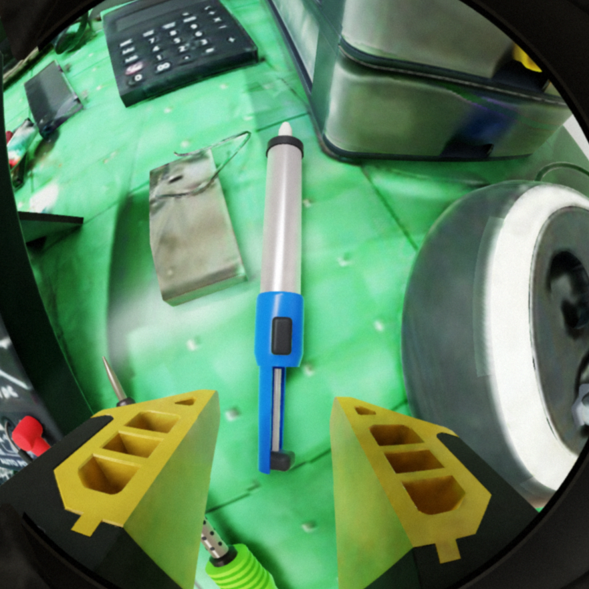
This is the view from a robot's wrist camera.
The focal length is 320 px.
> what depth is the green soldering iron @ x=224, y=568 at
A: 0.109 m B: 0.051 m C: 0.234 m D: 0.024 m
A
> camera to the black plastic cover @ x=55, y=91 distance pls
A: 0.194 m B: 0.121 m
A
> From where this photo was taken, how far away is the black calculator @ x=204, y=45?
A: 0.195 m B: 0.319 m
A
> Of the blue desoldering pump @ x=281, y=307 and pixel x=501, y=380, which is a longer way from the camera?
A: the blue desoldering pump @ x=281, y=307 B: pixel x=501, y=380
A
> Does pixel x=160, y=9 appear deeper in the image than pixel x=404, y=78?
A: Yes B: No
A
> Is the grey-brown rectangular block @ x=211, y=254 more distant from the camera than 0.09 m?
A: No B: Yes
B
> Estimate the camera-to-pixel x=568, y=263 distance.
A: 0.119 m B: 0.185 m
A
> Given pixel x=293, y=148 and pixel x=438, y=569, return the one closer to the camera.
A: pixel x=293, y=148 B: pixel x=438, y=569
B
